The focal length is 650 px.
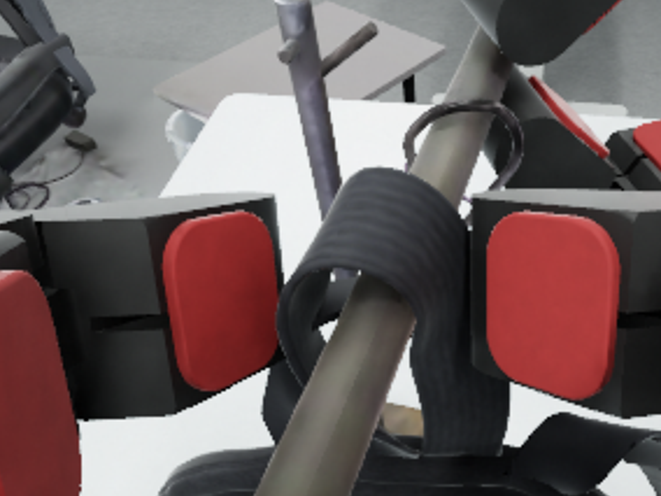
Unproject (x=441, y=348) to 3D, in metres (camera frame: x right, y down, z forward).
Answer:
(0.027, 0.025, 0.154)

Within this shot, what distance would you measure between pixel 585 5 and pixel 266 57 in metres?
1.10

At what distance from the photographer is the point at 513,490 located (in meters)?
0.19

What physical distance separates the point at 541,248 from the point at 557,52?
9.0 centimetres

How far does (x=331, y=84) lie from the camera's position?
1141 millimetres

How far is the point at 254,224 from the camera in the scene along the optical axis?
14.4 centimetres

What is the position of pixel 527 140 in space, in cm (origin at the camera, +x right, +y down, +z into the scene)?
(6.2, -3.2, 20.0)

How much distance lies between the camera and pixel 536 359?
0.396 ft

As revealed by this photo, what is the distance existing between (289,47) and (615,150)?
14.1 cm

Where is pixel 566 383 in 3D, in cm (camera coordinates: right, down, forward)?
(4.5, 2.5, 11.5)

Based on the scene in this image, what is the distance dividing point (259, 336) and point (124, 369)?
0.095 ft

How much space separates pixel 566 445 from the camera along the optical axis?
0.18 m

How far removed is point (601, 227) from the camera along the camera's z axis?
108 millimetres

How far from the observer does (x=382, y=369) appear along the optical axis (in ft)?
0.40

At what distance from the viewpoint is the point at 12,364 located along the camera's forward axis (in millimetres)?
81

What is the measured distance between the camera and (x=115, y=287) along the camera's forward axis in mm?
125
